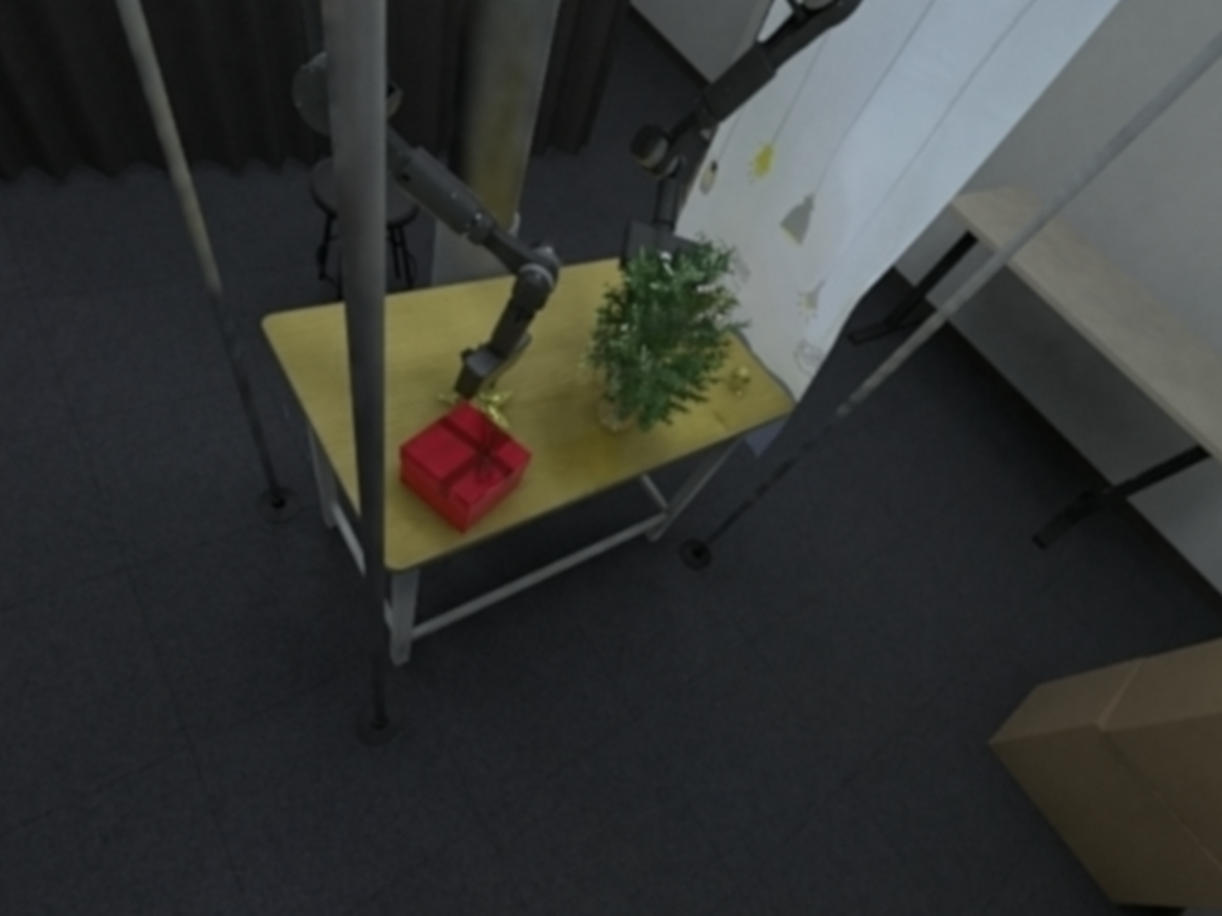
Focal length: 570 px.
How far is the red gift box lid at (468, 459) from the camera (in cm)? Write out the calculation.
True span ≈ 15.8 cm
Edge pixels: (429, 425), (501, 487)
Apparent span = √((501 − 429)² + (487 − 425)²) = 95 px
Distance from the camera = focal length × true span ÷ apparent span = 570 × 15.8 ÷ 95 = 94.8 cm
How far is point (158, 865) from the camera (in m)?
1.214
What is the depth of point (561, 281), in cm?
137.8
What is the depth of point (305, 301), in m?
2.064
